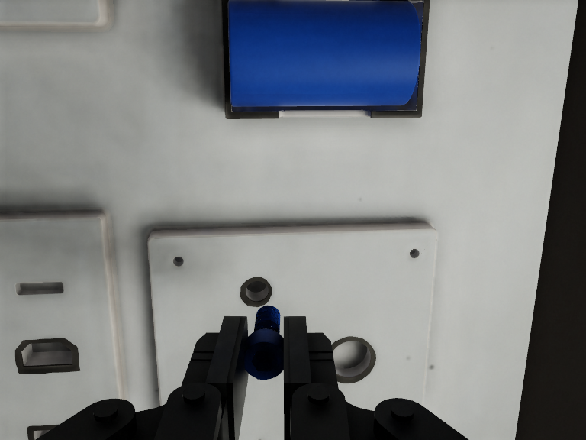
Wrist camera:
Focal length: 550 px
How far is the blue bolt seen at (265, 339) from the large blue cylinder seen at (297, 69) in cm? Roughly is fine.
8
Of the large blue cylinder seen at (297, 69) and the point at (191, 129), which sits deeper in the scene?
point at (191, 129)
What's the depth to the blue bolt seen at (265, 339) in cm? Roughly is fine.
16
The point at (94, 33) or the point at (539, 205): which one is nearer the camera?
point at (94, 33)
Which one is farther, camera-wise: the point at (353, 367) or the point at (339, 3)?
point at (353, 367)
